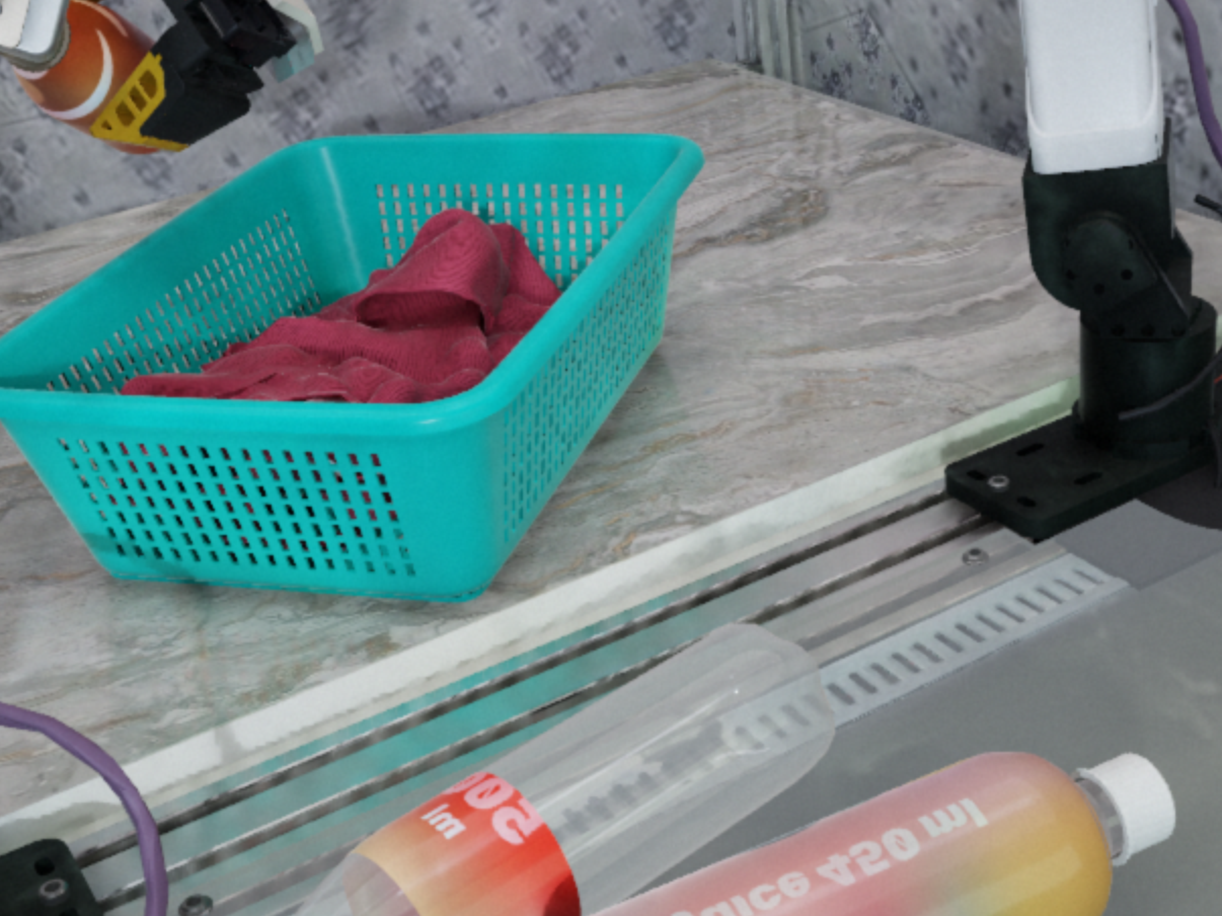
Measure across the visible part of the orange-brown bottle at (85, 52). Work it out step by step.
Actual span ≈ 5.6 cm
Endpoints: (43, 111), (114, 12)
Apparent span = √((114 − 43)² + (111 − 12)²) = 122 px
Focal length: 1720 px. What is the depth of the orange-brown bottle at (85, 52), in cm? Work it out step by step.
Depth = focal length × actual span / apparent span = 1720 × 5.6 / 122 = 79.0 cm
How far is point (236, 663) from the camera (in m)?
0.740
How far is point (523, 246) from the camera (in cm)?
98.9
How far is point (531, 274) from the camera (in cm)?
98.9
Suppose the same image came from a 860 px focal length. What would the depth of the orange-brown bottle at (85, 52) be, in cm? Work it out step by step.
Depth = focal length × actual span / apparent span = 860 × 5.6 / 122 = 39.5 cm
